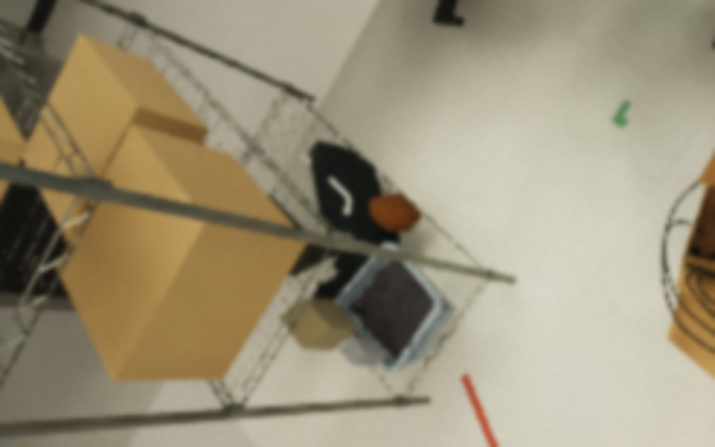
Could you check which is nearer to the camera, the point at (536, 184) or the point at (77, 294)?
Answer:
The closer one is the point at (77, 294).
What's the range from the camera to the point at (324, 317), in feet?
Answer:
6.2 ft from the camera.
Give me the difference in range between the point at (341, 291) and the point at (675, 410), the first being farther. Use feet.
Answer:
By about 1.6 ft.
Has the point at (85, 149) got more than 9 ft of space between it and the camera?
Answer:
No
